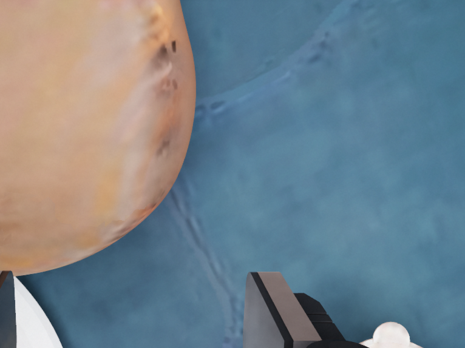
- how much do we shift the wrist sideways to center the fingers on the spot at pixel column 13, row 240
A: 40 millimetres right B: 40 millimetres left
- B
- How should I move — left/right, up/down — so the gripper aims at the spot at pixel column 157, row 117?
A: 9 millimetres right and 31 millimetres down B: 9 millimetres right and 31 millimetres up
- B
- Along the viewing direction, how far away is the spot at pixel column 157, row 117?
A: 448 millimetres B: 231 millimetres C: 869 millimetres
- B
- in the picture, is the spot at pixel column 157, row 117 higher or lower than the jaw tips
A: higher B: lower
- A
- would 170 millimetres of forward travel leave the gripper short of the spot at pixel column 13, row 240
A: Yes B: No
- B
